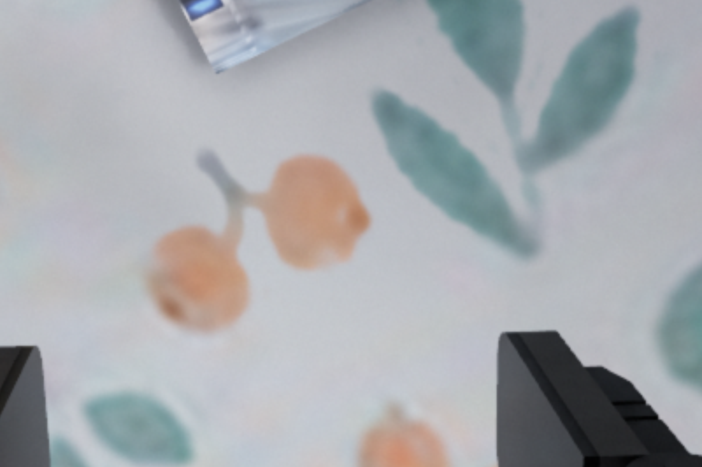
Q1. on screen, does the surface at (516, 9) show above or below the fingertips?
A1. above

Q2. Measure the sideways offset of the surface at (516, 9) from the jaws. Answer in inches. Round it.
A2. 2 in right

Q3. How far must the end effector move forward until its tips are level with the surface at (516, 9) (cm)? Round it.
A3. 10 cm

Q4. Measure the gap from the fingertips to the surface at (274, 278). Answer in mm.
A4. 99 mm

